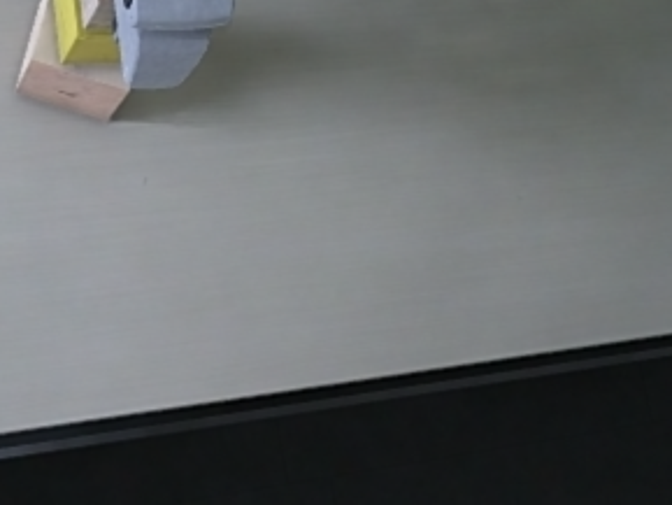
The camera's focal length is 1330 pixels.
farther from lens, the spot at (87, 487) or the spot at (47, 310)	spot at (87, 487)
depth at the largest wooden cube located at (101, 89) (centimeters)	103.0
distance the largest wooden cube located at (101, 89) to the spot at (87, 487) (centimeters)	87.8
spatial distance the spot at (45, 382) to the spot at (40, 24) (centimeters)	28.0
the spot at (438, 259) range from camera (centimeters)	118.7
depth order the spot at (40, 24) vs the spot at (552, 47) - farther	spot at (552, 47)
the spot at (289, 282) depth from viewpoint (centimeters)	112.9
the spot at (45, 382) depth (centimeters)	103.2
